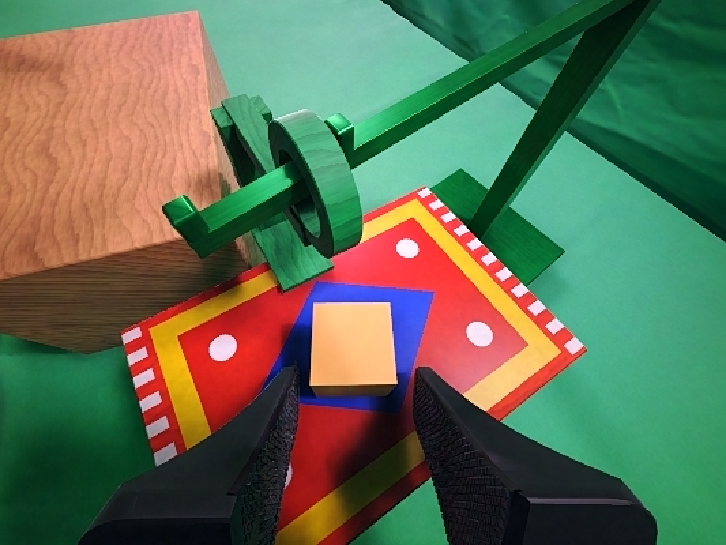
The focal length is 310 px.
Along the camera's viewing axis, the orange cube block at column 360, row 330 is 11.2 centimeters out.
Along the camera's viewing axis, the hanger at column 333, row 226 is 6.3 centimeters out.
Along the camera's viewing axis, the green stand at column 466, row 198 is 26.4 centimeters out.
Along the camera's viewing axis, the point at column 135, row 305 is 17.4 centimeters out.
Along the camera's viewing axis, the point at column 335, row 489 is 11.3 centimeters out.
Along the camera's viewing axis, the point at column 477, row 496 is 6.7 centimeters out.
